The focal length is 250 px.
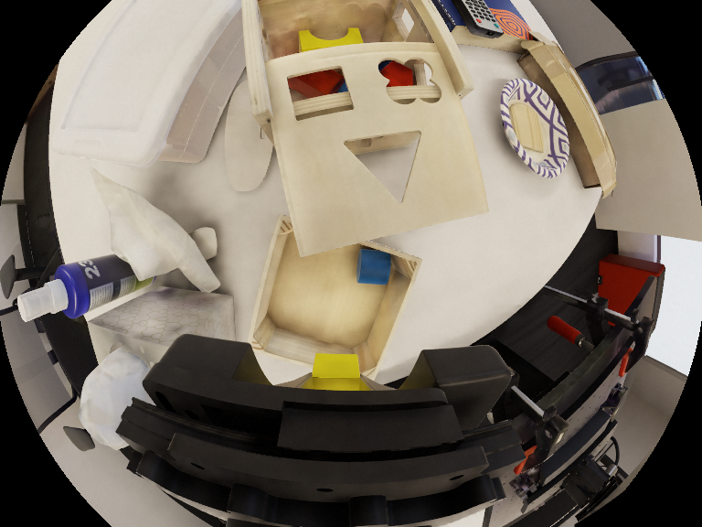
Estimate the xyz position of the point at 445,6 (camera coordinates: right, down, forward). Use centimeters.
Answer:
(12.8, -34.7, 18.1)

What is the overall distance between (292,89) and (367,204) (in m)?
0.201

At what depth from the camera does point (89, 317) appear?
9.50 inches

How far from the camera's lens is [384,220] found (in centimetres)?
13.6

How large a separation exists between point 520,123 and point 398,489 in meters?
0.401

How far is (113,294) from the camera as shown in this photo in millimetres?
166

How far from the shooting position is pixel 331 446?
0.029 meters

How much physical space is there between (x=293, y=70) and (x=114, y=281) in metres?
0.251

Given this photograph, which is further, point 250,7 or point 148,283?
point 148,283

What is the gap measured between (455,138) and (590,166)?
36.7 cm

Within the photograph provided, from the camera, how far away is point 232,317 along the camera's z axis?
0.259m

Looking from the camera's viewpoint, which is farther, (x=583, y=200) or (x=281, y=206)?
(x=583, y=200)

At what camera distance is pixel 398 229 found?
138 mm

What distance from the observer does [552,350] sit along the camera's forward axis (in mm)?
1279

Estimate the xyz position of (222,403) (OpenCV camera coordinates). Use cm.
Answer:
(-2.2, 2.3, 3.2)

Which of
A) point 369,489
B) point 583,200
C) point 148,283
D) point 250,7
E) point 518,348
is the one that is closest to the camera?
point 369,489

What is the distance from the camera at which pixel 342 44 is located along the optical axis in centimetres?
16.5

